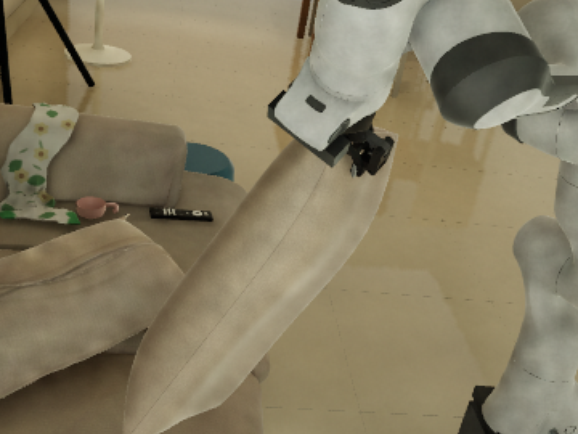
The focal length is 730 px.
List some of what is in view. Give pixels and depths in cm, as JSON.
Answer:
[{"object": "pink cup", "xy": [97, 208], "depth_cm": 180.4}, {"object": "beige pillow", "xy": [215, 311], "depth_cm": 94.2}, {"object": "remote control", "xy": [154, 212], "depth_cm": 181.4}, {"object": "floral cloth", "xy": [36, 139], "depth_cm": 178.4}]

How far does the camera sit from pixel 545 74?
64.2cm

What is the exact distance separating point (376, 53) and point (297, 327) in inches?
65.00

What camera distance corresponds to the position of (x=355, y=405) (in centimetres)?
195.5

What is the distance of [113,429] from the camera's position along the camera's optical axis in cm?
121.1

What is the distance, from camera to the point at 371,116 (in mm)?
788

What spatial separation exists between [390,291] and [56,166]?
47.47 inches

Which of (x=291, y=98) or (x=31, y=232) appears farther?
(x=31, y=232)

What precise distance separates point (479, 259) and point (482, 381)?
2.458 feet

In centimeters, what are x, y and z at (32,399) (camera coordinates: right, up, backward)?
(-43.5, -30.9, -124.0)

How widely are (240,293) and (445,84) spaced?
41.3cm

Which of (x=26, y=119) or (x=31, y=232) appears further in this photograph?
(x=26, y=119)

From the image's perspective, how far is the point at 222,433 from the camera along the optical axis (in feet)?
4.137

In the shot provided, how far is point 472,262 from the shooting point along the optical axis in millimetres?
2764

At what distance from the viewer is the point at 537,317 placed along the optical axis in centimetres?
124.4

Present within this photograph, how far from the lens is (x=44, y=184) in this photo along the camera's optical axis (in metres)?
1.797

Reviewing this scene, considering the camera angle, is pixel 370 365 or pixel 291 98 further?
pixel 370 365

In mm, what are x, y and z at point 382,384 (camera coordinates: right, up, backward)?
(262, -469, -2050)
